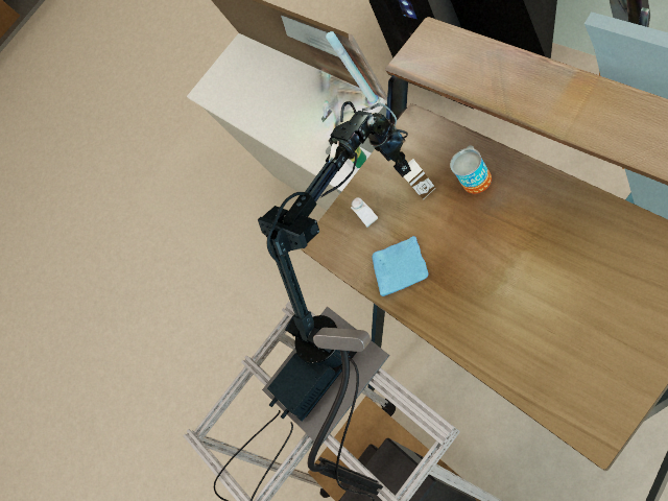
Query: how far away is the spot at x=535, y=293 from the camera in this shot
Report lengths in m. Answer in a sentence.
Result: The range from the camera to the spot at x=535, y=293 is 1.33 meters.
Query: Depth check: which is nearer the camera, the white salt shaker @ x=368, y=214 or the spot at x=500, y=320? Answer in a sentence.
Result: In this photo, of the white salt shaker @ x=368, y=214 and the spot at x=500, y=320, the one closer to the camera is the spot at x=500, y=320.
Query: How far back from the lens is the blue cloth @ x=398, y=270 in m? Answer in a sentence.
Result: The distance from the camera to the blue cloth @ x=398, y=270 is 1.49 meters.
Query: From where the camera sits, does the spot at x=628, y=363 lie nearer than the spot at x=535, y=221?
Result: Yes
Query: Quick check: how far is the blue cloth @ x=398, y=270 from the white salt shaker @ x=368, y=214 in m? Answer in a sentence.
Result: As the crow flies, the blue cloth @ x=398, y=270 to the white salt shaker @ x=368, y=214 is 0.16 meters.
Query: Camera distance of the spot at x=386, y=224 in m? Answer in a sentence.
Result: The spot at x=386, y=224 appears at a camera distance of 1.57 meters.
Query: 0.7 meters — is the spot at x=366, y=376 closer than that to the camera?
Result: No
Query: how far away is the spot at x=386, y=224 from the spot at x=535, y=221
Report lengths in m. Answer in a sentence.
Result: The vector from the spot at x=535, y=221 to the spot at x=386, y=224 has a length of 0.34 meters.
